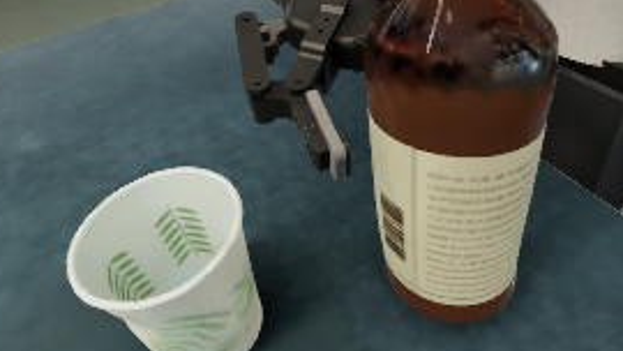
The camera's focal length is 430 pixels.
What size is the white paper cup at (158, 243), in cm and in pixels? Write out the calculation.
Real span ≈ 9.7 cm
Edge pixels: (103, 202), (262, 320)
Span in pixels = √((262 - 103)² + (320 - 202)²) = 198 px
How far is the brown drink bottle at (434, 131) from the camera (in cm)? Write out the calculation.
Real span ≈ 6.1 cm
Edge pixels: (369, 131), (544, 131)
Span in pixels = 544 - 369 = 175 px
Depth = focal length · real span / span in pixels = 430 · 6.1 / 175 = 15.0 cm
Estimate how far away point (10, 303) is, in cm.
25.7
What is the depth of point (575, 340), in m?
0.205
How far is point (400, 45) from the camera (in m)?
0.132
